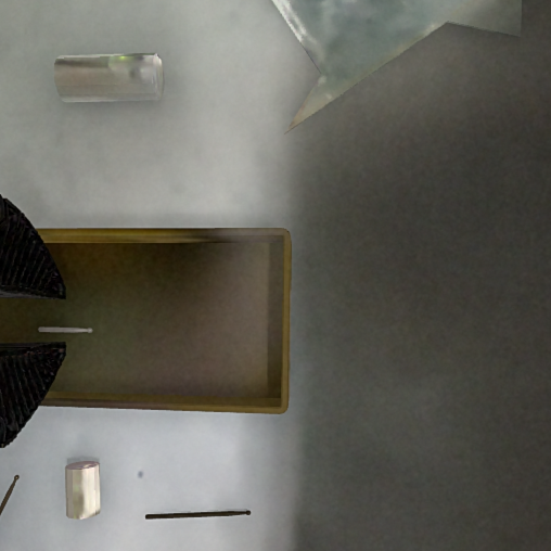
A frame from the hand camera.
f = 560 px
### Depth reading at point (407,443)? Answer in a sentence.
In this image, the depth of point (407,443) is roughly 21.1 centimeters.

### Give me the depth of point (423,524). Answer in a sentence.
From the viewpoint of this photo, point (423,524) is 20.8 centimeters away.

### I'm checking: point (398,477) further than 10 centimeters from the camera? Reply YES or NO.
YES

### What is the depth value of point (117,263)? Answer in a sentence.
The camera is separated from point (117,263) by 21.5 centimeters.

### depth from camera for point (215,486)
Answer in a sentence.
The camera sees point (215,486) at a depth of 21.2 centimeters.

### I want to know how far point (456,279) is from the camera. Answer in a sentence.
Seen from the camera, point (456,279) lies at a depth of 21.5 centimeters.

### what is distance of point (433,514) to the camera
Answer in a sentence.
The estimated depth of point (433,514) from the camera is 20.8 centimeters.

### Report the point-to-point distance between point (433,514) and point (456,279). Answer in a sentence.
Measured point to point, point (433,514) and point (456,279) are 8.9 centimeters apart.

